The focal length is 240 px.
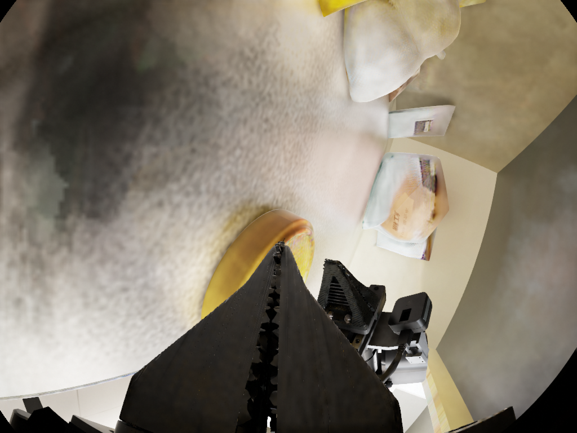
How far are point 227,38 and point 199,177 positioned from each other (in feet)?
0.194

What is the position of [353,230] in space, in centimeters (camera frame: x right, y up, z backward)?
(13.7, -2.9, -49.0)

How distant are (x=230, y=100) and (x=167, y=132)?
3.2 cm

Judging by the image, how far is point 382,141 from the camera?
1.471ft

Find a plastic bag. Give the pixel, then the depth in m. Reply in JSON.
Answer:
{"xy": [418, 181], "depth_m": 0.447}

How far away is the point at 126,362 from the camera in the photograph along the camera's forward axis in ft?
0.271

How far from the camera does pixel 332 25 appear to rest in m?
0.132

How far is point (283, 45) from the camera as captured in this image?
0.103 m

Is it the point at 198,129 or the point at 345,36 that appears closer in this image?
the point at 198,129

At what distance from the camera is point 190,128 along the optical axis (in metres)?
0.081

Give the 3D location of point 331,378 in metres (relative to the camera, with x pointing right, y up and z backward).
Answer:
(0.007, -0.027, -0.033)

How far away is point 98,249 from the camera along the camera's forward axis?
0.062m

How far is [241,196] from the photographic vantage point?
0.124m

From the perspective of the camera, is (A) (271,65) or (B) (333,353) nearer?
(B) (333,353)

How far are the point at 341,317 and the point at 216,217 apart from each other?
0.193 m

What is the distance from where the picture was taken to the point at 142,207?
75mm

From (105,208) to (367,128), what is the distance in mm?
322

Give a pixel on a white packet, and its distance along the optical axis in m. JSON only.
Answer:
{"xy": [420, 124], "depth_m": 0.425}

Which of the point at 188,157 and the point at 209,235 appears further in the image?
the point at 209,235
